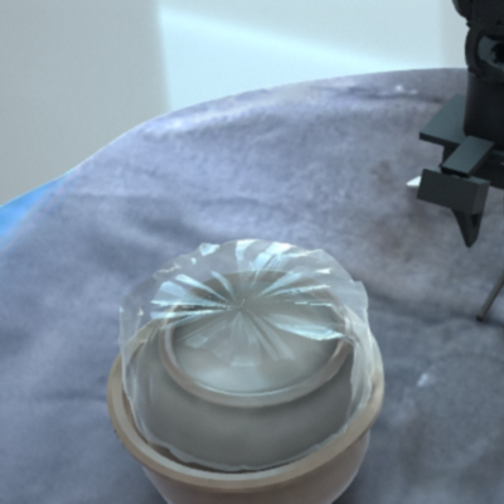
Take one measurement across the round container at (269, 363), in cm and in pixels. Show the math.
Real size ≈ 18.4 cm
Edge pixels: (110, 371), (382, 371)
Size in the image = 382 − 110 = 272 px
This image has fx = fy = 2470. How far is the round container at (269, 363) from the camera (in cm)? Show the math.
Distance = focal length × real size ÷ size in the image = 2470 × 18.4 ÷ 272 = 167.1 cm
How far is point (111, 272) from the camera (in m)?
1.881
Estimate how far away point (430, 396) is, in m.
1.771
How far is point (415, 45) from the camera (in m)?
3.053
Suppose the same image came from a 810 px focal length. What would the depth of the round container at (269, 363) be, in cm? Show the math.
Distance = focal length × real size ÷ size in the image = 810 × 18.4 ÷ 272 = 54.8 cm
